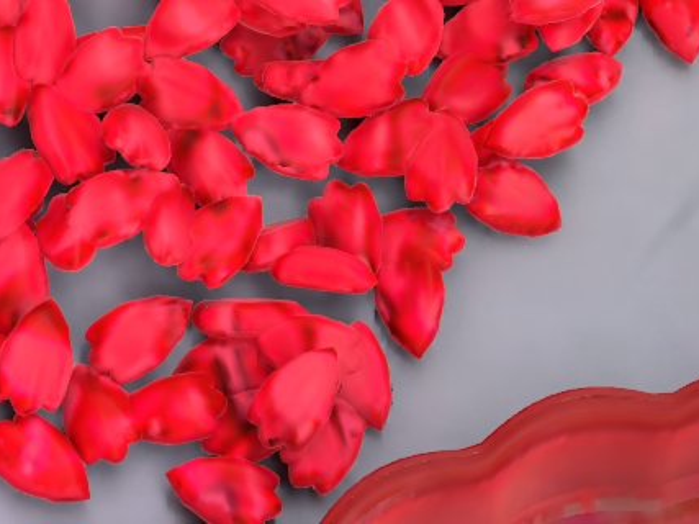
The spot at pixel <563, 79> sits 50.2 centimeters from the camera.
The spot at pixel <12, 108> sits 49.2 centimeters from the camera.
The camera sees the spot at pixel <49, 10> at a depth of 49.5 centimeters.
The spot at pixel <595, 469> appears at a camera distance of 46.6 centimeters.
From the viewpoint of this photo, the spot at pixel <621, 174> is 51.0 centimeters away.
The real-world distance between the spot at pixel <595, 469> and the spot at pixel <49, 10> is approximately 12.7 centimeters.
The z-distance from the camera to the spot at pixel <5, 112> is 49.2 centimeters.
